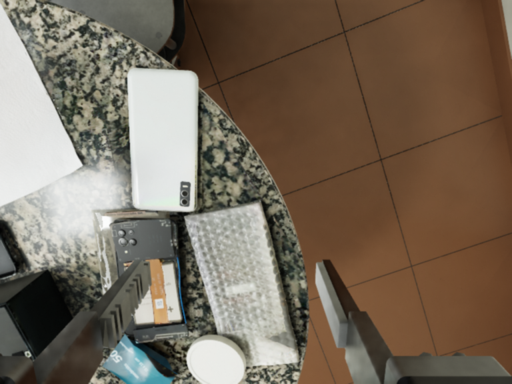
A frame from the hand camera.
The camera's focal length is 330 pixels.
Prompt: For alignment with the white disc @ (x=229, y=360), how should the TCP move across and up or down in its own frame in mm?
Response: 22 mm to the left / 238 mm down

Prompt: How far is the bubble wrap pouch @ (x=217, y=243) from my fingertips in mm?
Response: about 241 mm

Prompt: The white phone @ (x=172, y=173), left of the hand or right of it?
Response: left

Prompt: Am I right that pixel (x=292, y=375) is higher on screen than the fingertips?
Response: no

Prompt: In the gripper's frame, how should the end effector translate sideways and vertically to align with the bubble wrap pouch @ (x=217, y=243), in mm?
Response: 34 mm to the left / 83 mm down

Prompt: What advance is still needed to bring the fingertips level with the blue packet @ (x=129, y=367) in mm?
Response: about 207 mm

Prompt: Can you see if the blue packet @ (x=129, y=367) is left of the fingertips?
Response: yes

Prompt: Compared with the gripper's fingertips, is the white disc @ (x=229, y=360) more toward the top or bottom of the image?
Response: bottom

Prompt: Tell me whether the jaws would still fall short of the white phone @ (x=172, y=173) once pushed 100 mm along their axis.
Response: yes

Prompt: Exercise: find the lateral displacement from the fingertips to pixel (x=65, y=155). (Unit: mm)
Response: 205 mm to the left

